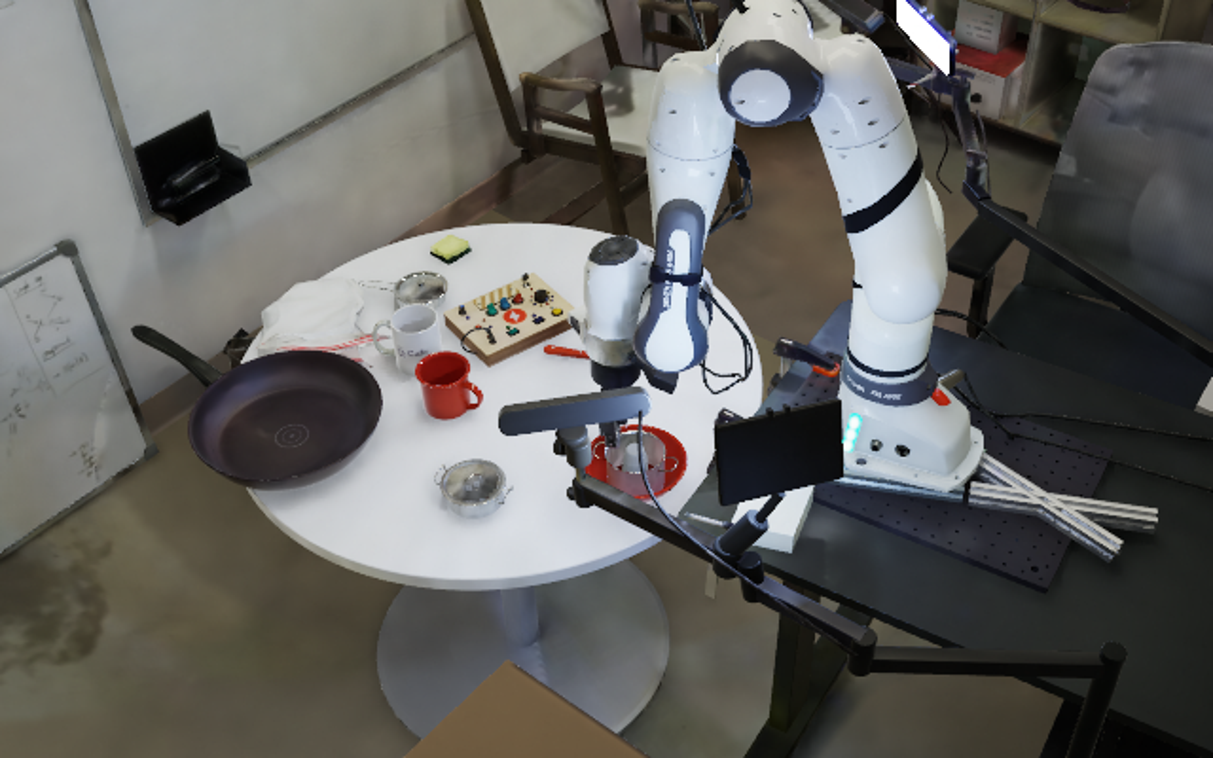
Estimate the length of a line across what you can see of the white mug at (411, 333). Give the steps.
Physical size ≈ 11.3 cm
Endpoints: (389, 355), (434, 311)
Size in pixels = sqrt((434 - 389)^2 + (355 - 311)^2) = 63 px
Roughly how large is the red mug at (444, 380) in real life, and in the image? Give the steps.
Physical size ≈ 11.7 cm
Endpoints: (432, 352), (460, 416)
Size in pixels = sqrt((460 - 432)^2 + (416 - 352)^2) = 70 px
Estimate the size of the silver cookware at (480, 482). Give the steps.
Physical size ≈ 10.3 cm
Endpoints: (439, 482), (506, 482)
Size in pixels = 506 - 439 = 67 px
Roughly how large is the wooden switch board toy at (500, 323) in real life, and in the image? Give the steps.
Physical size ≈ 20.2 cm
Endpoints: (460, 343), (560, 295)
Size in pixels = sqrt((560 - 460)^2 + (343 - 295)^2) = 111 px
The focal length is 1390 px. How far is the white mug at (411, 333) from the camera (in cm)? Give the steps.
Distance from the camera = focal length * physical size / size in pixels = 1390 * 11.3 / 63 = 249.3 cm
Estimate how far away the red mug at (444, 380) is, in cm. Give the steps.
Distance from the camera = focal length * physical size / size in pixels = 1390 * 11.7 / 70 = 232.3 cm
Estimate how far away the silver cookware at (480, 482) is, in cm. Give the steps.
Distance from the camera = focal length * physical size / size in pixels = 1390 * 10.3 / 67 = 213.7 cm
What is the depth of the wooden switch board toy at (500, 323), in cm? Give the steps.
Distance from the camera = focal length * physical size / size in pixels = 1390 * 20.2 / 111 = 253.0 cm
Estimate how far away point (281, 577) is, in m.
3.031
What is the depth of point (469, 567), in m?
2.067
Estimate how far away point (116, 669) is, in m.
2.858
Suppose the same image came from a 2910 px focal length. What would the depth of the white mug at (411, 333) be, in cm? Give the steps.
Distance from the camera = focal length * physical size / size in pixels = 2910 * 11.3 / 63 = 522.0 cm
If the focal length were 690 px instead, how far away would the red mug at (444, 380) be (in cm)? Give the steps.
Distance from the camera = focal length * physical size / size in pixels = 690 * 11.7 / 70 = 115.3 cm
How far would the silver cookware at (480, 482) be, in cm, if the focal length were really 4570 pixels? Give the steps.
Distance from the camera = focal length * physical size / size in pixels = 4570 * 10.3 / 67 = 702.6 cm
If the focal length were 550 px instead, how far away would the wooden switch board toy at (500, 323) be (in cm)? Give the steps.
Distance from the camera = focal length * physical size / size in pixels = 550 * 20.2 / 111 = 100.1 cm
